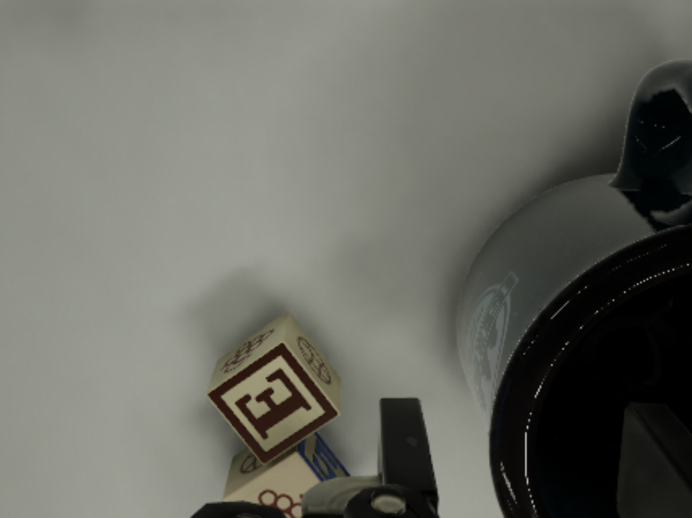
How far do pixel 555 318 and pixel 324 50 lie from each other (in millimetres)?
120

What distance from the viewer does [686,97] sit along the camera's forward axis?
22.2cm

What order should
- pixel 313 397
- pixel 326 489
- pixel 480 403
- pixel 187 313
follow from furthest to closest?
pixel 187 313 > pixel 313 397 > pixel 480 403 > pixel 326 489

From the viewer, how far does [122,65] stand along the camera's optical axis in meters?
0.28

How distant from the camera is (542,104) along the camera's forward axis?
0.935 ft

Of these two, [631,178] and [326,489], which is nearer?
[326,489]

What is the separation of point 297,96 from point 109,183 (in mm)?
65

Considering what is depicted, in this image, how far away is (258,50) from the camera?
28.1 centimetres

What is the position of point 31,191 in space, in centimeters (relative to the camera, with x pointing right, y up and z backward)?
(-9.9, 2.1, -29.1)

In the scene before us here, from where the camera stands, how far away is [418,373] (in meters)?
0.31

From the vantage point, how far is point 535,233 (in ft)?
0.85

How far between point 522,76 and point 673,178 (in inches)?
2.14

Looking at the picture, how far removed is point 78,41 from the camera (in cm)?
28.0

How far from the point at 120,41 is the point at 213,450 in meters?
0.14

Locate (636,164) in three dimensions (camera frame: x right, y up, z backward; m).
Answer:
(0.083, 0.027, -0.266)

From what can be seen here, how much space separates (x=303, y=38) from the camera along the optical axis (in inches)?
11.02
